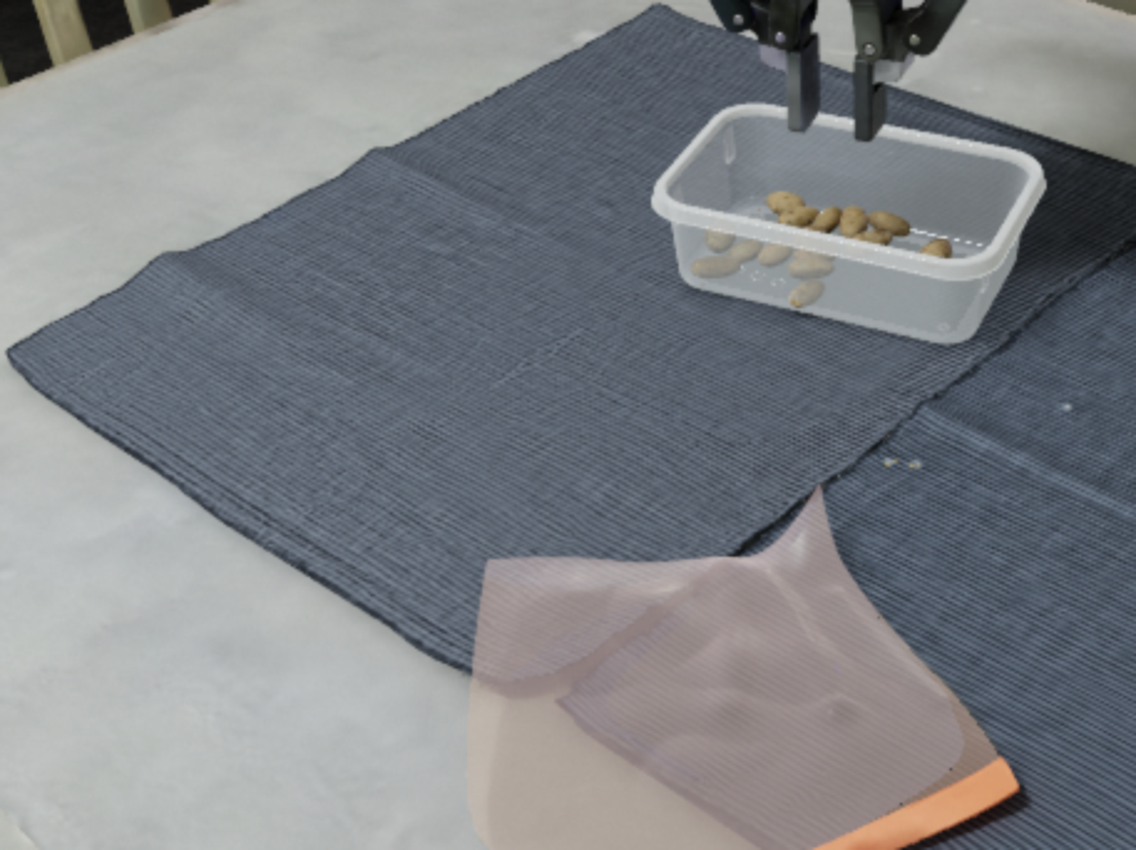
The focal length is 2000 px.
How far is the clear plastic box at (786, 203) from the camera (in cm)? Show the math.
Physical span: about 15.7 cm
Edge pixels: (663, 175), (1016, 255)
Span in the image = sqrt((1016 - 663)^2 + (255 - 175)^2) = 362 px
Distance from the camera = focal length * physical span / span in the image = 2000 * 15.7 / 362 = 86.7 cm
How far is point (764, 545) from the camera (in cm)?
73.8
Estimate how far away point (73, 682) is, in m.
0.71
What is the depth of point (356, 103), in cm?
106.5
